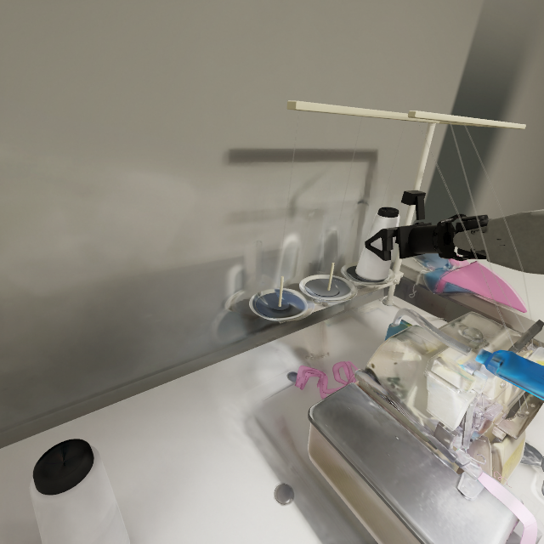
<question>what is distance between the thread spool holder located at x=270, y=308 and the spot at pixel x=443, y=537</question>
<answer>42.4cm.</answer>
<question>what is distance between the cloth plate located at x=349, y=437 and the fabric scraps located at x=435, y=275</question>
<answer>74.0cm.</answer>
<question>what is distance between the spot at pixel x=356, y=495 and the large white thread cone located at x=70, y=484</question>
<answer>30.3cm.</answer>
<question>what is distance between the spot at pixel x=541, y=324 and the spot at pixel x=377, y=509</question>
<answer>31.3cm.</answer>
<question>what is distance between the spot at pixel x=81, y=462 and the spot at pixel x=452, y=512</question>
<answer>36.2cm.</answer>
